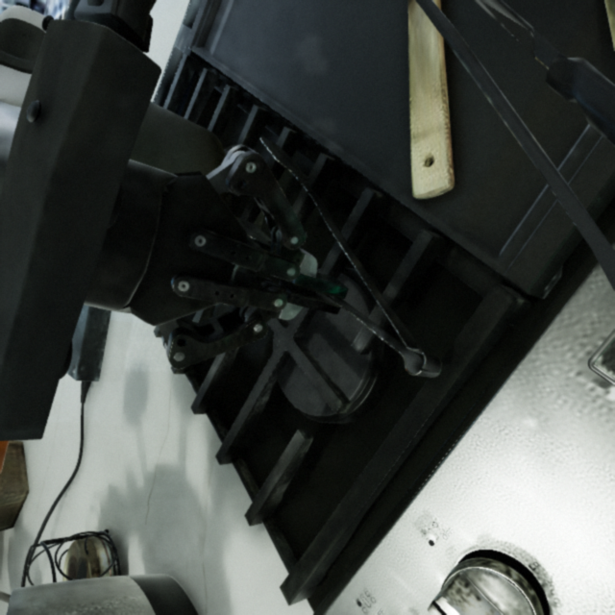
Q1. Tell me the distance from the camera to the wire coaster holder at (x=43, y=544). Roughly is fine. Don't use digits.
A1. fifty-eight centimetres

Q2. Does the cast iron grate at (x=472, y=344) lie farther from the camera than the wooden spoon at (x=426, y=132)? (yes/no)
A2. no

Q3. What is the distance between the camera and the spot at (x=489, y=451)? Roughly is fine. Don't use digits.
A3. twenty-nine centimetres

Q4. what is distance between the cast iron grate at (x=472, y=344) and the wire coaster holder at (x=43, y=544)
Roughly is fine. Don't use digits.
A4. fifty-four centimetres

Q5. What is the depth value of the spot at (x=182, y=210)? Roughly is fine. Don't use digits.
A5. twenty-six centimetres

Q6. From where this photo was taken, how far away is the spot at (x=47, y=216)? Roughly is fine. Don't use digits.
A6. sixteen centimetres

Q7. Let me know the depth of the spot at (x=93, y=321). Roughly is fine. Don't use digits.
A7. seventy-two centimetres

